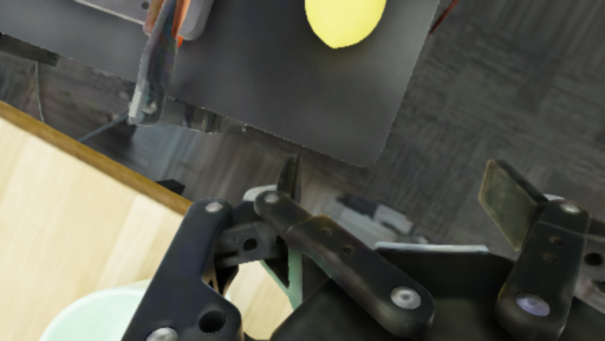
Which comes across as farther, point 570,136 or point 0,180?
point 570,136

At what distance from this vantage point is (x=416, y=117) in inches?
38.54

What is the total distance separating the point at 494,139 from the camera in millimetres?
956

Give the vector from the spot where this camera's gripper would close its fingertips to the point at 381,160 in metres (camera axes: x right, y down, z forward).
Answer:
(0.187, -0.027, 0.829)

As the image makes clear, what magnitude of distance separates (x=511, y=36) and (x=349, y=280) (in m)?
1.096

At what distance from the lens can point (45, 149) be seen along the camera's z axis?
0.944 ft

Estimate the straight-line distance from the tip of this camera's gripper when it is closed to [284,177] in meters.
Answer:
0.060

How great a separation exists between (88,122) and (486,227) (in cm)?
125.9

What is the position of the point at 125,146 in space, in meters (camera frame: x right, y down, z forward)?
(-0.564, -0.077, 1.096)

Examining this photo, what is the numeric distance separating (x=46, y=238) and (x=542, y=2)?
3.878ft

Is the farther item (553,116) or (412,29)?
(553,116)

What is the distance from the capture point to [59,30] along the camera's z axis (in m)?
0.278

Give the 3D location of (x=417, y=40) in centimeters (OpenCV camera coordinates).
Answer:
(8.2, -9.2, 24.4)

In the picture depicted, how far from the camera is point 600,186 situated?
3.044 ft

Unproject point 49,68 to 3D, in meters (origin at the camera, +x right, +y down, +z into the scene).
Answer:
(-0.823, -0.332, 1.116)

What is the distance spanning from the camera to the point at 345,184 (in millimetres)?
1014

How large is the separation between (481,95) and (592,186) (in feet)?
1.258

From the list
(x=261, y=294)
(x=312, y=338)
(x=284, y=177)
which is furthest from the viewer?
(x=261, y=294)

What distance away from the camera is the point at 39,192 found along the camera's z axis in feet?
0.954

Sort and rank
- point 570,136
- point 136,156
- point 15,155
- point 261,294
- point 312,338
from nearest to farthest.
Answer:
point 312,338
point 261,294
point 15,155
point 570,136
point 136,156

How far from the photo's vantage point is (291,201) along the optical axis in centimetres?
11.4

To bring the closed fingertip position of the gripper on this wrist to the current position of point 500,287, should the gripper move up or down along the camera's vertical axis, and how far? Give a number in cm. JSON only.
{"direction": "down", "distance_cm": 3.1}

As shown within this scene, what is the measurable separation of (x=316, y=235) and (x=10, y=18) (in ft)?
1.123

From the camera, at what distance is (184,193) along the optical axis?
108.0 centimetres

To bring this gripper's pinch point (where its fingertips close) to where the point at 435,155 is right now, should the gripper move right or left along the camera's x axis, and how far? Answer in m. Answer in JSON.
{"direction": "right", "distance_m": 0.337}

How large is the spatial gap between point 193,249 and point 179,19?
204 mm

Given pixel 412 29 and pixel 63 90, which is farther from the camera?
pixel 63 90
